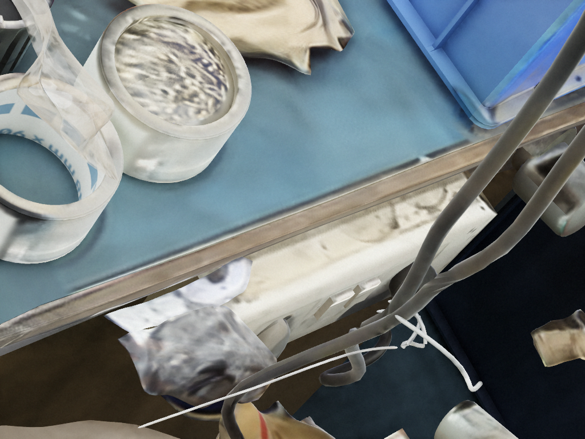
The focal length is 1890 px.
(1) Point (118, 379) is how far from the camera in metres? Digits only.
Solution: 1.364
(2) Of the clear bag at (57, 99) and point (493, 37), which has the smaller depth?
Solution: clear bag at (57, 99)
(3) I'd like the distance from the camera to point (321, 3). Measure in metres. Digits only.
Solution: 1.143
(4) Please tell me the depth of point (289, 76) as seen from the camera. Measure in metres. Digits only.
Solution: 1.141
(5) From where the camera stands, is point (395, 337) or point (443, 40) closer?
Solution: point (443, 40)
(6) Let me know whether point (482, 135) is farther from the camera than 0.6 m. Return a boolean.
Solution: True
